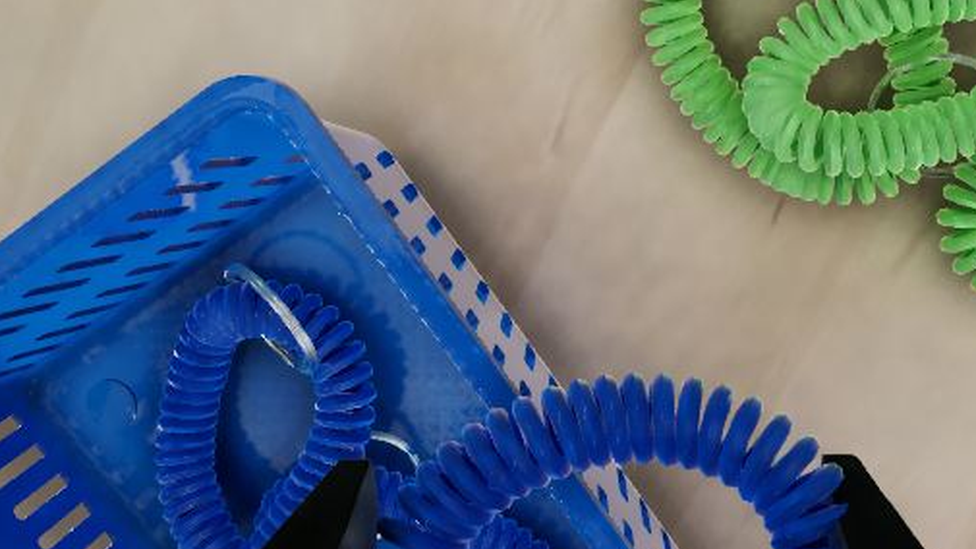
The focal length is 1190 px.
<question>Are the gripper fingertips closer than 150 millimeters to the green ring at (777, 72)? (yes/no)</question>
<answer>yes</answer>
